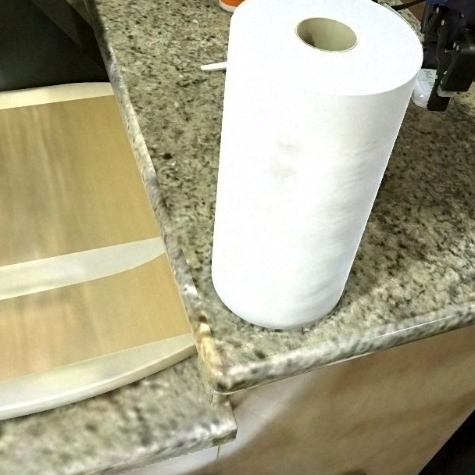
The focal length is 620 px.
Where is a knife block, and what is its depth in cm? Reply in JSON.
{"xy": [36, 49], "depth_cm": 88.2}
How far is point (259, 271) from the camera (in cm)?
53.4
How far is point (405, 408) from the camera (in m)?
0.894
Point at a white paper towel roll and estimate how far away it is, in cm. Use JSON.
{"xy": [305, 119], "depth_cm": 40.4}
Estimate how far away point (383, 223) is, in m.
0.700
